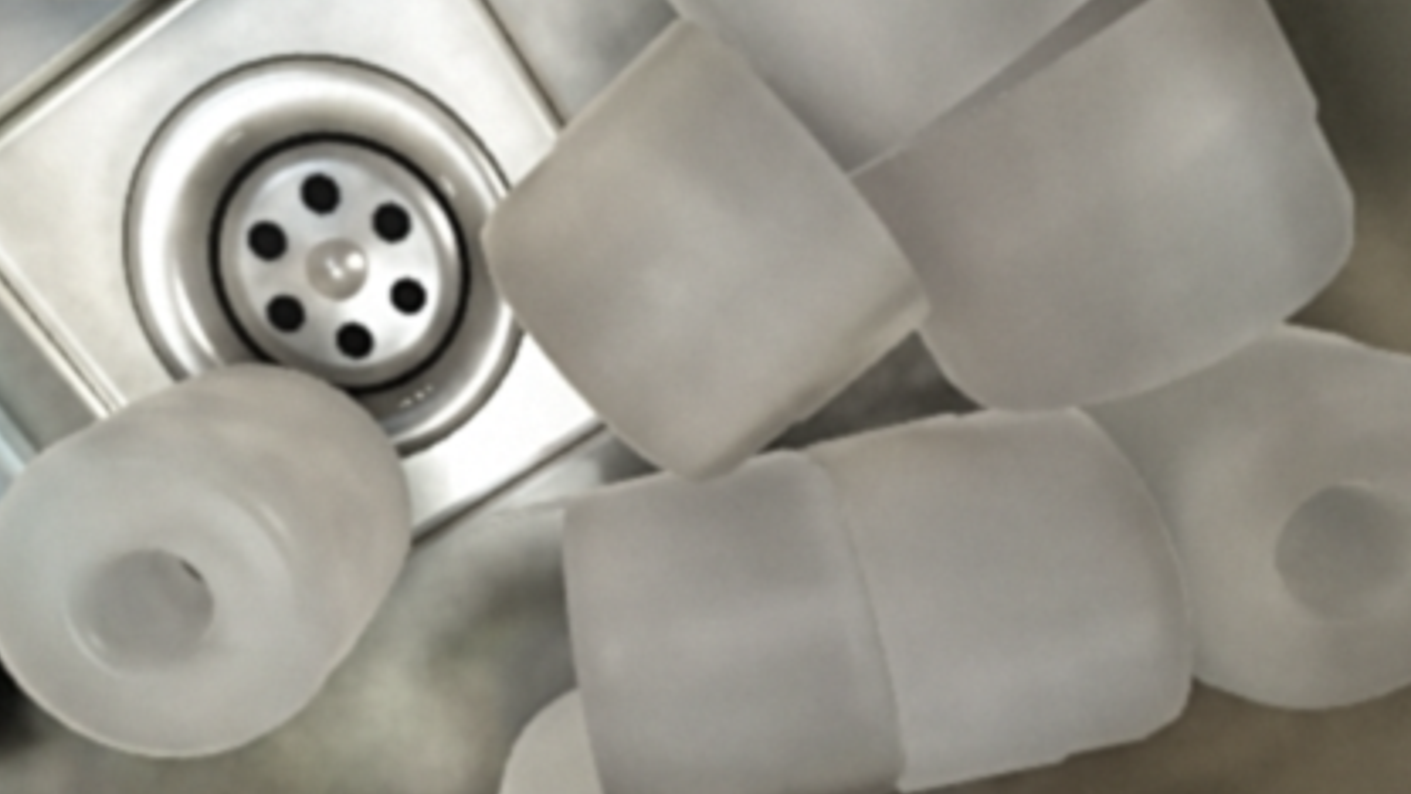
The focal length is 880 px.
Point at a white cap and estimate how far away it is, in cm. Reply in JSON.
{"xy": [669, 303], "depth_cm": 10.1}
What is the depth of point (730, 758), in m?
0.112
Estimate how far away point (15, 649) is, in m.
0.122
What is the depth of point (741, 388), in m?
0.106
